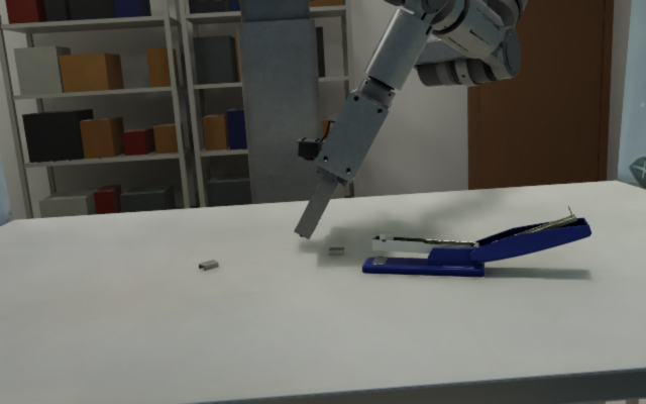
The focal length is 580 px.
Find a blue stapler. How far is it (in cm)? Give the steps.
Pixel: (438, 263)
Endpoints: (362, 266), (591, 231)
Size in the image = sqrt((591 - 362)**2 + (266 - 231)**2) = 232 px
Physical size ~ 22.0 cm
Distance = focal length * physical size / size in the image = 580 * 22.0 / 232 = 55.0 cm
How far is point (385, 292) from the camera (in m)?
0.55
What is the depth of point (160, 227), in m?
0.85
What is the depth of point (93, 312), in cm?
54.0
